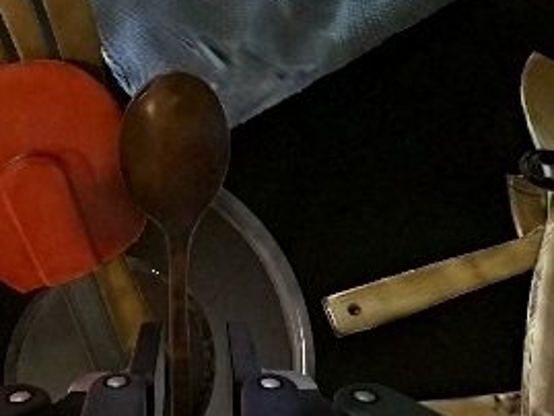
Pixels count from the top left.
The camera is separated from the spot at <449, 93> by 45.9 cm.
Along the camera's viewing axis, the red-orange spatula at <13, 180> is 16.8 cm out.
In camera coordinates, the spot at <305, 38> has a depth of 42.8 cm.
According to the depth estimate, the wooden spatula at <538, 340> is 36.9 cm from the camera.
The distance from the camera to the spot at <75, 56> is 16.4 cm.
